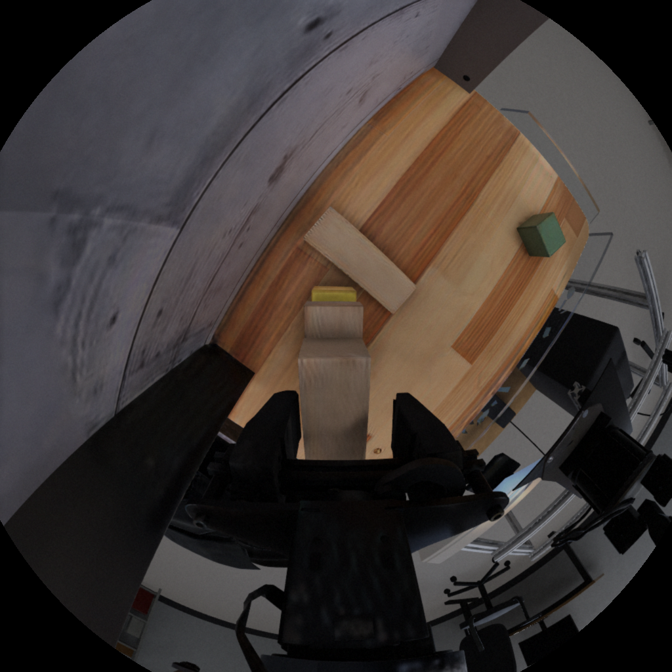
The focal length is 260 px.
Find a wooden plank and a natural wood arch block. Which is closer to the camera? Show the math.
Wooden plank: pixel (319, 319), depth ≈ 12.7 cm
Natural wood arch block: pixel (321, 369), depth ≈ 10.2 cm
Comparison: 10.2 < 12.7
Closer: natural wood arch block
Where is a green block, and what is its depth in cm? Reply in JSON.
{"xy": [531, 232], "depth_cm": 16.7}
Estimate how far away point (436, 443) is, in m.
0.08
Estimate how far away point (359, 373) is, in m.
0.10
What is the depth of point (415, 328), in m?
0.21
